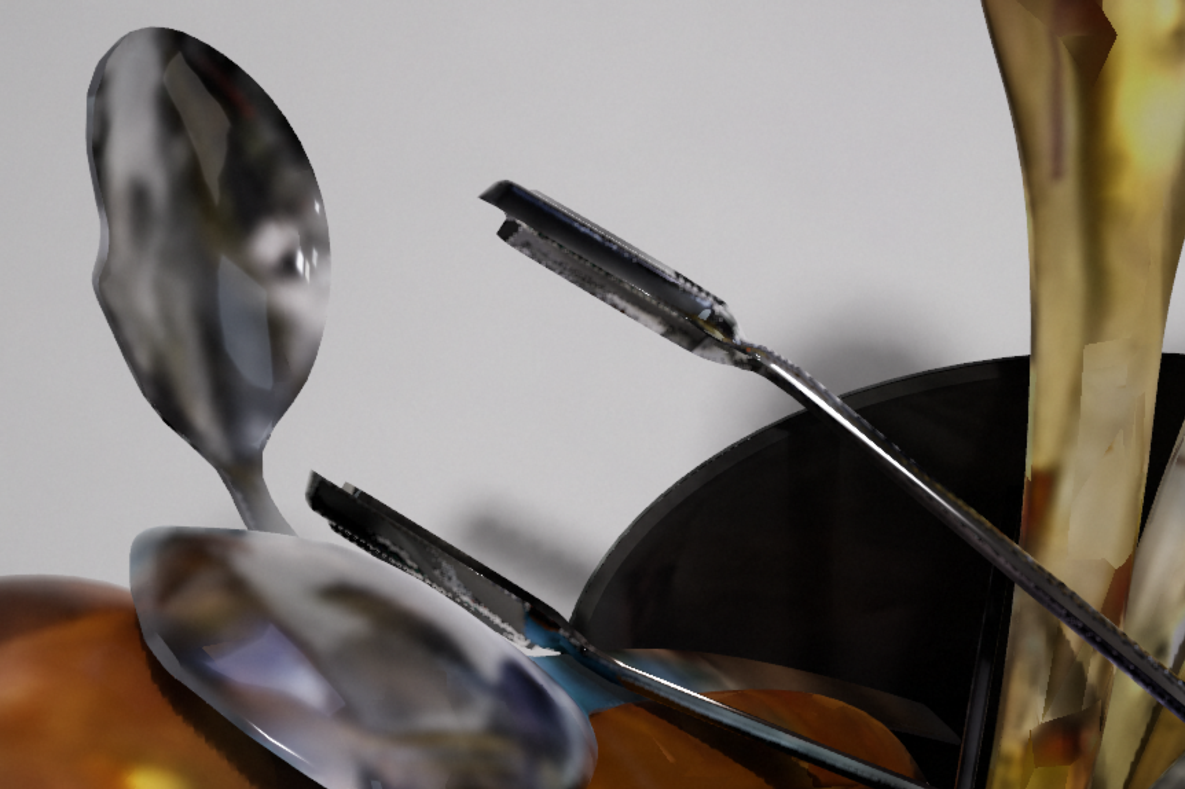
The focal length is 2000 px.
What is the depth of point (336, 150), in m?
0.533
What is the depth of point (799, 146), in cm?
52.4
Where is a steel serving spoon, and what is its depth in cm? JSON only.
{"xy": [473, 711], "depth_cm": 25.1}
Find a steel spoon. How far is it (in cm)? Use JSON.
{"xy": [189, 334], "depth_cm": 28.3}
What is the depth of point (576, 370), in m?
0.505
